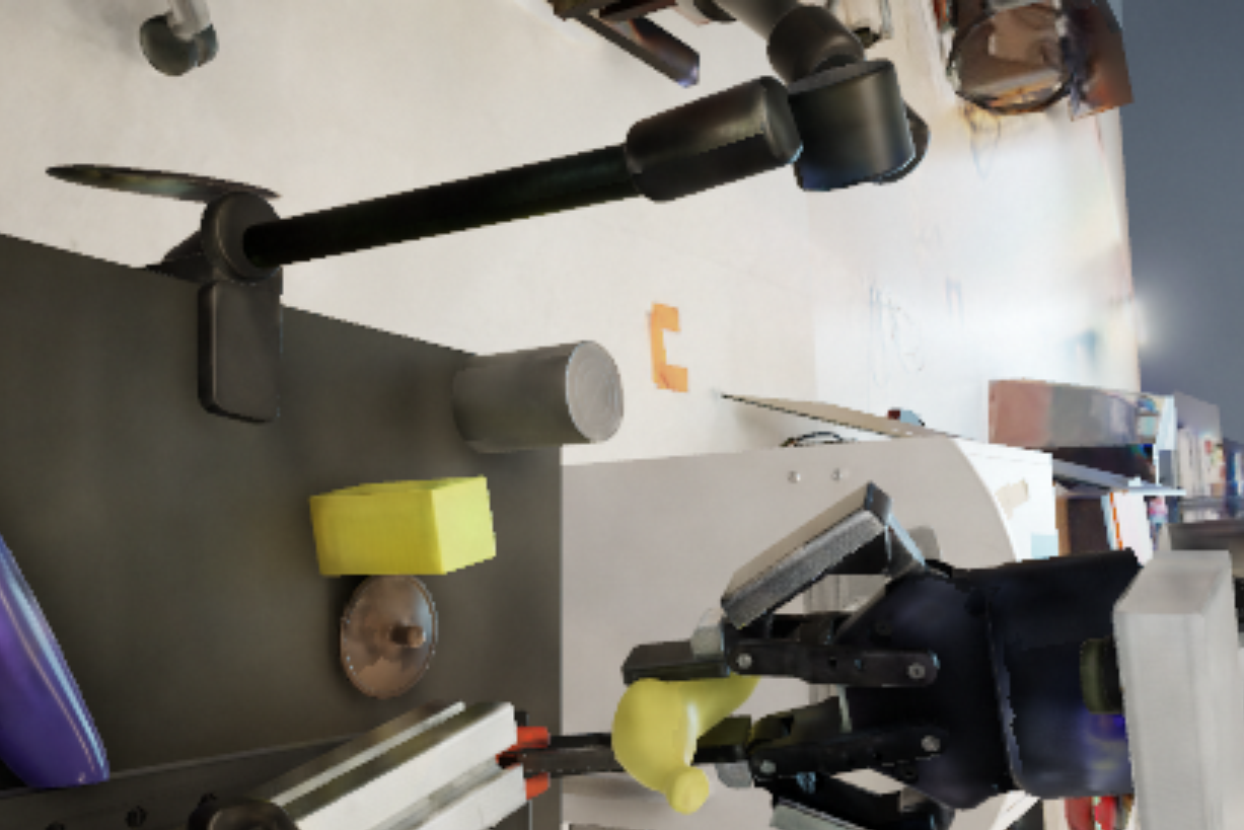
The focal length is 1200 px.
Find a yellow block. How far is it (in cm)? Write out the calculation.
Pixel: (451, 536)
Edge pixels: (313, 534), (492, 522)
Span in pixels = √((492 − 313)² + (534 − 522)²) = 179 px
Real span ≈ 6.8 cm
Distance = focal length × real span / span in pixels = 1200 × 6.8 / 179 = 45.6 cm
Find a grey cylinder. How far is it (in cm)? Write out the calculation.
Pixel: (515, 384)
Edge pixels: (450, 405), (623, 388)
Span in pixels = √((623 − 450)² + (405 − 388)²) = 174 px
Real span ≈ 7.4 cm
Distance = focal length × real span / span in pixels = 1200 × 7.4 / 174 = 51.0 cm
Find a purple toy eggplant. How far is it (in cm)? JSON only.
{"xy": [34, 719], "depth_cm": 32.5}
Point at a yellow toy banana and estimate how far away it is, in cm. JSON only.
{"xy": [661, 734], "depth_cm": 38.8}
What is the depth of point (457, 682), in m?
0.51
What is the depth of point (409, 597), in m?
0.47
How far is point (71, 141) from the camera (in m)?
1.15
